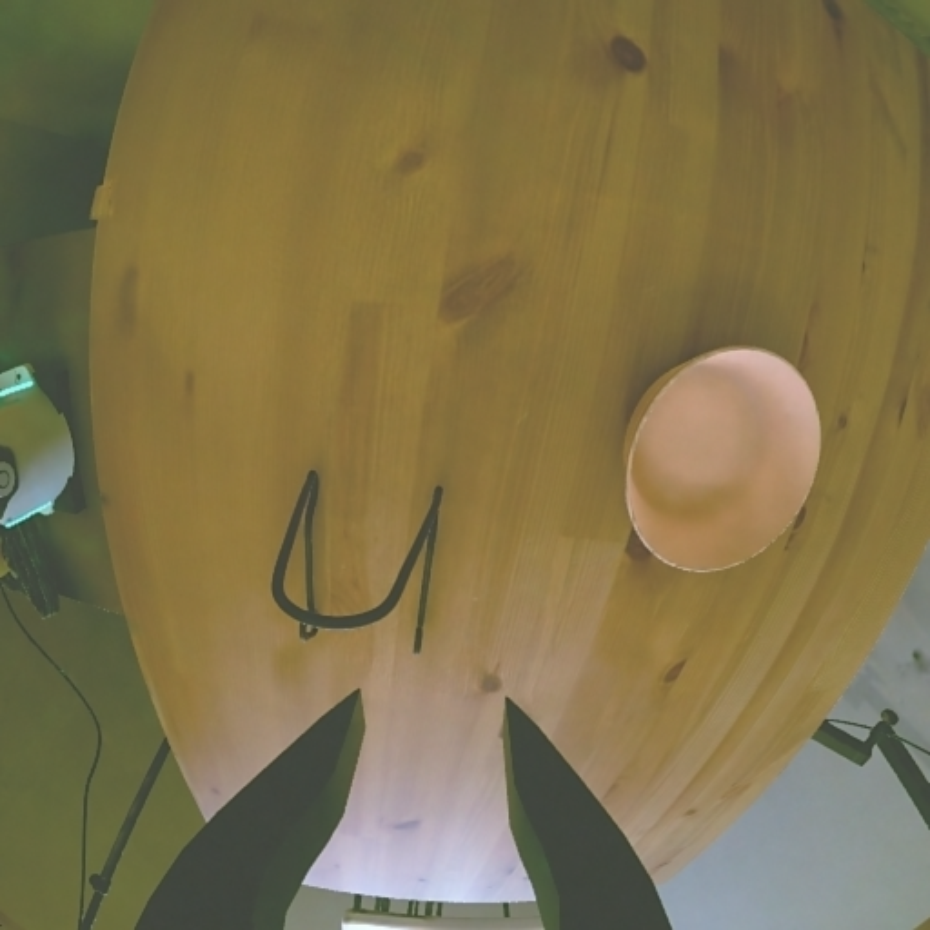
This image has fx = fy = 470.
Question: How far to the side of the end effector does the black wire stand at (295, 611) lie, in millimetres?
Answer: 48 mm left, roughly.

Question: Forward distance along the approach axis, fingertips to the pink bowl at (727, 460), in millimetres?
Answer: Close to 167 mm.

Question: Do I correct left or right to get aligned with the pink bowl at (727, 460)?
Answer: I'm going with right.

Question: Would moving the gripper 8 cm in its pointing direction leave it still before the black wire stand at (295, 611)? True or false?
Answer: False.

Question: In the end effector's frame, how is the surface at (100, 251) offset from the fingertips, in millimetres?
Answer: In the end effector's own frame, reaching the surface at (100, 251) takes a move of 222 mm left, 182 mm up and 134 mm forward.

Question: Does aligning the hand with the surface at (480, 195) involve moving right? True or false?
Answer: True.

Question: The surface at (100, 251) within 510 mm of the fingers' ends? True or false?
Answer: True.

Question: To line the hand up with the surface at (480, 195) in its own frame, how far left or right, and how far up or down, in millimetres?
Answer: Move the gripper 17 mm right and 187 mm up.

